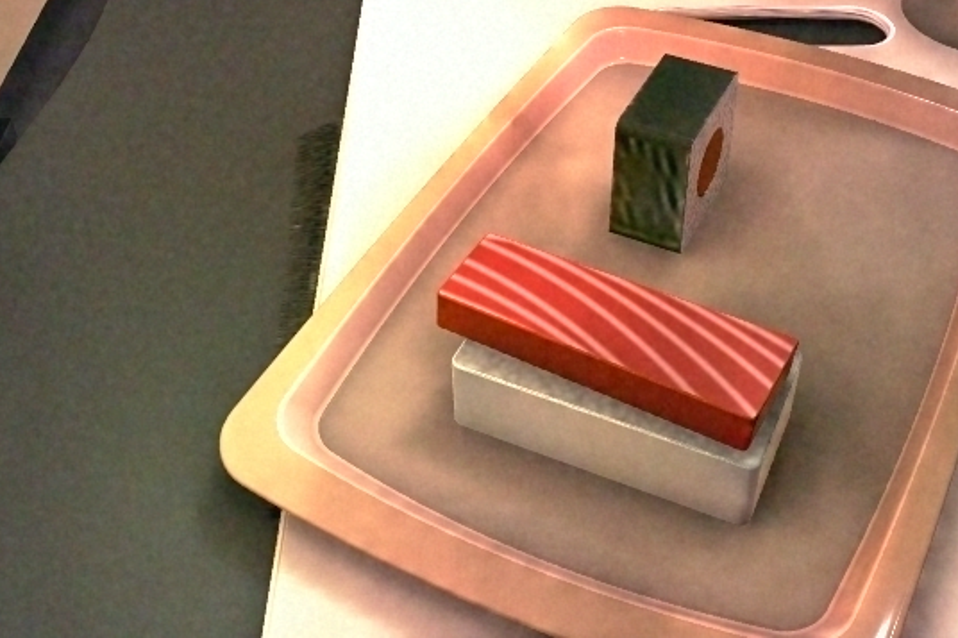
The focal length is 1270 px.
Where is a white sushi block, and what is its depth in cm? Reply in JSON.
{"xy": [522, 404], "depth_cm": 27.6}
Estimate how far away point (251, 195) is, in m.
0.367
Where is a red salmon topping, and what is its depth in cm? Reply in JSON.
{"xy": [506, 313], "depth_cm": 27.3}
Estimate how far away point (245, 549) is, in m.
0.276
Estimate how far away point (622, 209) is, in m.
0.333
